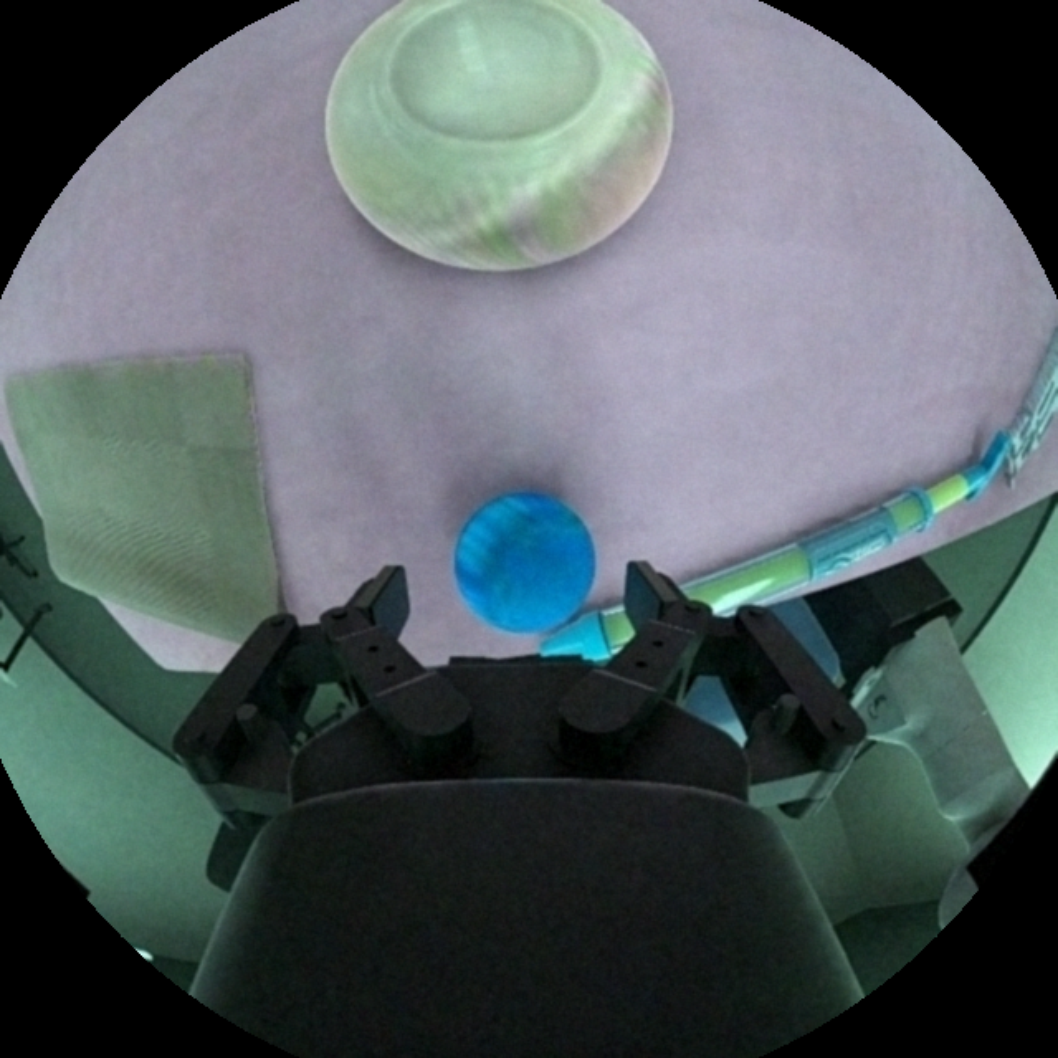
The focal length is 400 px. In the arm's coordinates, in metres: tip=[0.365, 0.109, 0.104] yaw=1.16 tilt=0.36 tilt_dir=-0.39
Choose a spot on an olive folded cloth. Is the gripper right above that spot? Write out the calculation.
Olive folded cloth: pixel (154, 508)
Spot straight below the gripper: (514, 505)
Gap right in the picture ≈ -0.239 m
Gap up in the picture ≈ 0.013 m
Picture right, in the arm's axes = (cos(yaw), sin(yaw)) = (cos(1.16), sin(1.16)) = (0.399, 0.917)
Picture up, in the arm's axes = (-sin(yaw), cos(yaw)) = (-0.917, 0.399)
Move = gap right · picture right + gap up · picture up = -0.239 · (0.399, 0.917) + 0.013 · (-0.917, 0.399) = (-0.107, -0.214) m
Target = tip + move = (0.365, 0.109) + (-0.107, -0.214) = (0.258, -0.105) m
Distance to move = √((-0.107)² + (-0.214)²) = 0.239 m
Lined up (within 0.02 m)? 0.239 ≥ 0.02, so no
